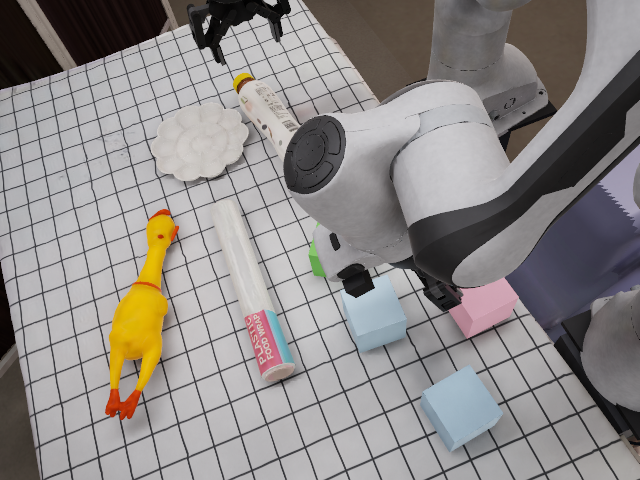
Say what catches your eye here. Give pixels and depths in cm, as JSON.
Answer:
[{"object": "light blue cube", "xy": [474, 414], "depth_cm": 68.3}, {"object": "white drink bottle", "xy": [262, 101], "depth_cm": 98.1}, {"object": "plastic food wrap roll", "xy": [268, 351], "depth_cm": 77.4}, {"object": "white paint palette", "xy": [195, 154], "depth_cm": 101.8}, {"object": "rubber chicken", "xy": [138, 320], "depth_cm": 80.4}]

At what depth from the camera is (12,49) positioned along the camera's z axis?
132.5 cm

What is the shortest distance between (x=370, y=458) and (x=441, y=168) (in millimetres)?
453

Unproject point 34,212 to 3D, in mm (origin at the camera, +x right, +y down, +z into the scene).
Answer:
(-500, -48, 995)

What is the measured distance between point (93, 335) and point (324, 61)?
2.134ft

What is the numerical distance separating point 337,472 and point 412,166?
456 millimetres

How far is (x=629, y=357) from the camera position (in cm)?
66.7

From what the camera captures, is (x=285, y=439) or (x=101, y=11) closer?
(x=285, y=439)

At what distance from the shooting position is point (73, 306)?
89.4 centimetres

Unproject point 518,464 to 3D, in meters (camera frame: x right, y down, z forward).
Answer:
(0.249, 0.282, 0.714)

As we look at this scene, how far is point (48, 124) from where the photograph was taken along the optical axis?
3.604 ft

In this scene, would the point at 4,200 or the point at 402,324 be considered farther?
the point at 4,200

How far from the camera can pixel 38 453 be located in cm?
78.7

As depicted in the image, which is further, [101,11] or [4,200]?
[101,11]

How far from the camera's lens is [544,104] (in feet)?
3.21

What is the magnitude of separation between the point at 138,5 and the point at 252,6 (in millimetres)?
1202

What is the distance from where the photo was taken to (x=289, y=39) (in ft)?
3.75

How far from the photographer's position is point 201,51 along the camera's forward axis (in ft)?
3.79
